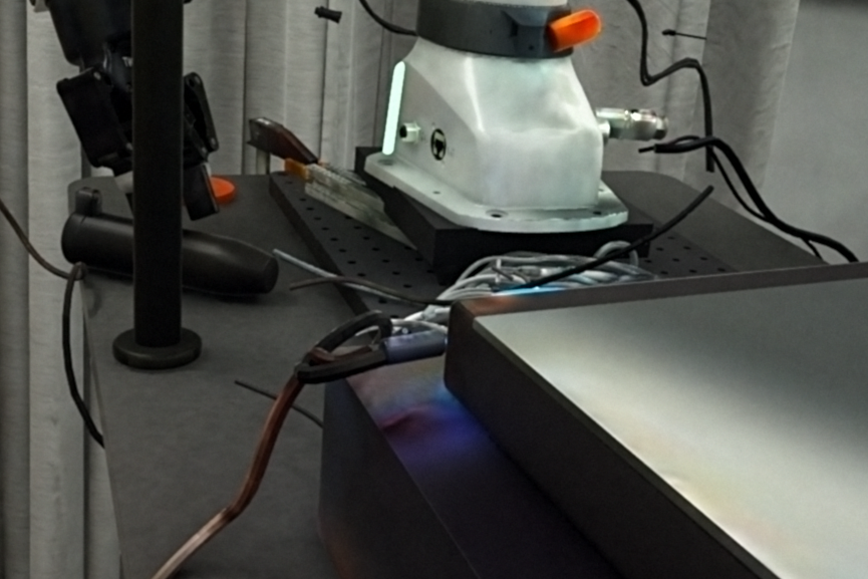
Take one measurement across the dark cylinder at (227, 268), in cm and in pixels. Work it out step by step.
True size ≈ 3.8 cm
Endpoints: (222, 294), (233, 239)
Size in the image = √((233 - 222)² + (294 - 239)²) = 56 px
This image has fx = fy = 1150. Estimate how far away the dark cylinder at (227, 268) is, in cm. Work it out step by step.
Depth = focal length × true size / size in the image = 1150 × 3.8 / 56 = 78.0 cm
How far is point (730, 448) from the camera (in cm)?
34.8
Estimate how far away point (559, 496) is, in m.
0.382
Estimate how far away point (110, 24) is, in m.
0.739
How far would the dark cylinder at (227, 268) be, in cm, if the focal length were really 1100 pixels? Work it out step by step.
Depth = focal length × true size / size in the image = 1100 × 3.8 / 56 = 74.6 cm
